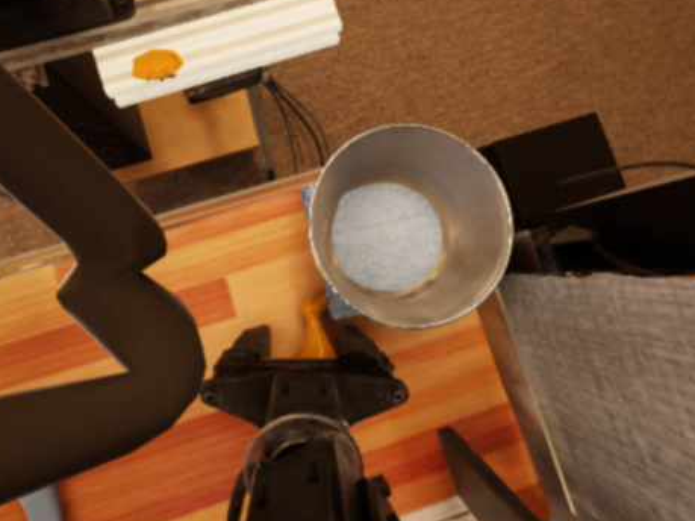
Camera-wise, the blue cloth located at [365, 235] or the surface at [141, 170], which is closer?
blue cloth located at [365, 235]
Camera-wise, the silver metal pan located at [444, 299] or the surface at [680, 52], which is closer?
silver metal pan located at [444, 299]
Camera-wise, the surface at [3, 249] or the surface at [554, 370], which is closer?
surface at [554, 370]
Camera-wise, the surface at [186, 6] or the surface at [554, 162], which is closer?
surface at [186, 6]
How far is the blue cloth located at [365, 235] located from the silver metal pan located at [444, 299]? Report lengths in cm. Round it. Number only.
6
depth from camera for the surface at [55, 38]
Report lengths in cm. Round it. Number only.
18
